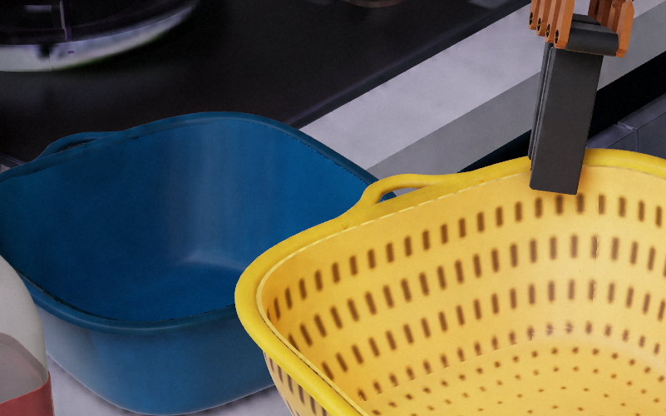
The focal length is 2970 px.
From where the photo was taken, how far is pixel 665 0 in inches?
78.79

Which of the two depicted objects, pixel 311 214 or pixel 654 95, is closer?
pixel 311 214

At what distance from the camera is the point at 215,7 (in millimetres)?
2006

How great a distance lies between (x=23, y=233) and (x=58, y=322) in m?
0.123

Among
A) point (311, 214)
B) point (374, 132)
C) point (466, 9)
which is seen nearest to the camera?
point (311, 214)

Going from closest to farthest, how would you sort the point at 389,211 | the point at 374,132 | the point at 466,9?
the point at 389,211 → the point at 374,132 → the point at 466,9

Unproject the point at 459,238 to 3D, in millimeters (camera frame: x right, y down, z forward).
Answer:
(57, 14, 1347)

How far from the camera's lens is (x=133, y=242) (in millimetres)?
1692

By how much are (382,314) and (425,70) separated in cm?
60.9

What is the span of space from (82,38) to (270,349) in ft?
2.409

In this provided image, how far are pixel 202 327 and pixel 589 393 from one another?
9.92 inches

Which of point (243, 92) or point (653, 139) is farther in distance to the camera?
point (653, 139)

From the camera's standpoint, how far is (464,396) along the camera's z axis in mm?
1338

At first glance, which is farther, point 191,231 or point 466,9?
point 466,9

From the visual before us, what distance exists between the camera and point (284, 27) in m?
1.974

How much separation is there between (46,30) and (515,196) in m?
0.645

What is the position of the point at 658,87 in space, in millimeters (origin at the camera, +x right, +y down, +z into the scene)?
(225, -83, 2053)

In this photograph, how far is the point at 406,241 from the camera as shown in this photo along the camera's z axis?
4.372 feet

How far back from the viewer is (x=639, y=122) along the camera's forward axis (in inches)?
79.67

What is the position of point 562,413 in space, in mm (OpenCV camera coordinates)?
(102, 91, 1324)

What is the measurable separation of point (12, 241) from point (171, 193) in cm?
10.5

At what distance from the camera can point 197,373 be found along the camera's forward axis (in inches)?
60.49

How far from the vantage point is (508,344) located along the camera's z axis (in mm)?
1361
